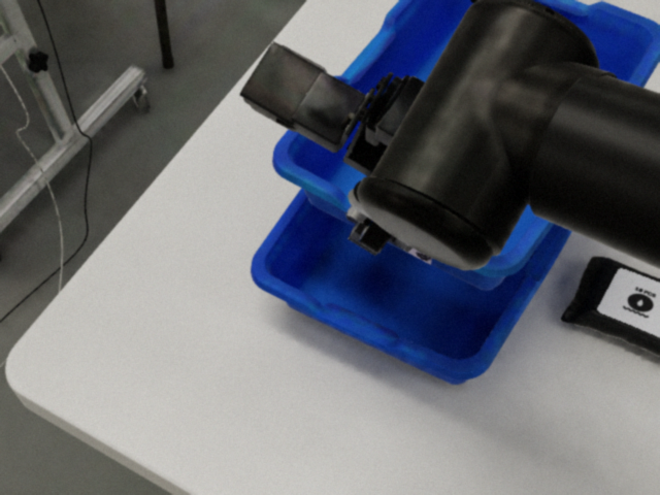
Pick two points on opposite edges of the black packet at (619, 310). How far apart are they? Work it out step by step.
Physical size: about 7.0 cm
Opposite edges: (610, 336), (635, 268)
Apparent size = sqrt((635 - 610)^2 + (336 - 268)^2) = 72 px
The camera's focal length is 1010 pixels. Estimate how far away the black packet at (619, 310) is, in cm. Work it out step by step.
Distance from the camera = focal length * physical size / apparent size = 1010 * 7.0 / 72 = 98.2 cm
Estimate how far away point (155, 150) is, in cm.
211.5
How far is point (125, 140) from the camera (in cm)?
213.6
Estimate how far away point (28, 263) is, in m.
1.98
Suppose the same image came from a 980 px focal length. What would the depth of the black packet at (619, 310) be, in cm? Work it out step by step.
Distance from the camera = focal length * physical size / apparent size = 980 * 7.0 / 72 = 95.3 cm
